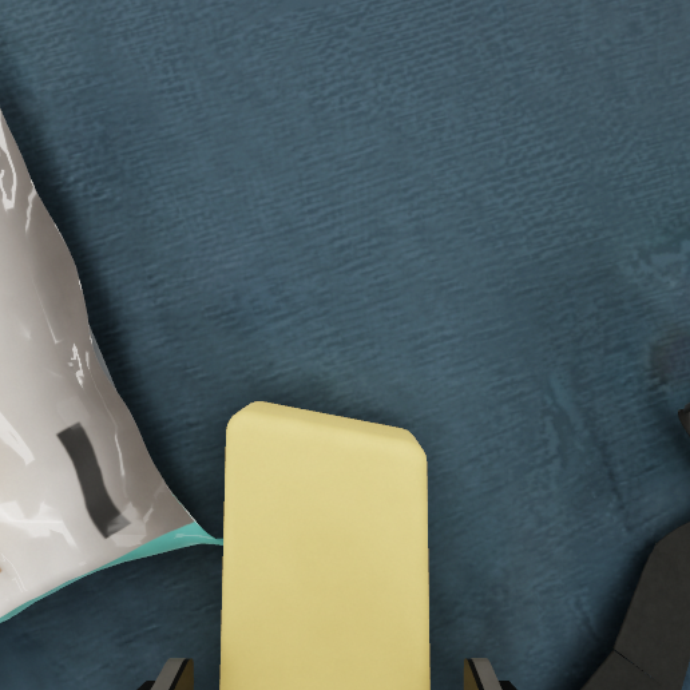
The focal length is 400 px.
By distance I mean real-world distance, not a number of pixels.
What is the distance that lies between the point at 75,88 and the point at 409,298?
0.153m

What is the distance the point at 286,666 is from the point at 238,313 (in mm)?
120

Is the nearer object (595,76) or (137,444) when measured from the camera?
(137,444)

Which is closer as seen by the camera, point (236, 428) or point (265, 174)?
point (236, 428)

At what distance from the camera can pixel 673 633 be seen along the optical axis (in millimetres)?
145

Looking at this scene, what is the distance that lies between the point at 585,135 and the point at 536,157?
2.0cm

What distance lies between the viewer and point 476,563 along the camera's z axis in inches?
6.12

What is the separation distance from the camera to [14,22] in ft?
0.495

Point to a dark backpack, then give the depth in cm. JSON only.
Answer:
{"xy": [653, 619], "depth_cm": 14.5}

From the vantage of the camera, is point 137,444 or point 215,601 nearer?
point 137,444

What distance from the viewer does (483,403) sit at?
6.06 inches

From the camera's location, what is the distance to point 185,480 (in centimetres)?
15.5

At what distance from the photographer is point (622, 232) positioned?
0.152 m

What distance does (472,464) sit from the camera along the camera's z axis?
0.155 m

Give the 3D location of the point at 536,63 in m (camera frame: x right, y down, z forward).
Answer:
(0.074, -0.109, 0.151)

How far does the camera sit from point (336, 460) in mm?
128

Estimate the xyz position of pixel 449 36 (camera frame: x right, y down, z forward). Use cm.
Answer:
(4.1, -12.0, 15.1)

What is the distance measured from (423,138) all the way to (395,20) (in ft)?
0.154

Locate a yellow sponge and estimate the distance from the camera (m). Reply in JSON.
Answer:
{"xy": [328, 484], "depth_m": 0.128}
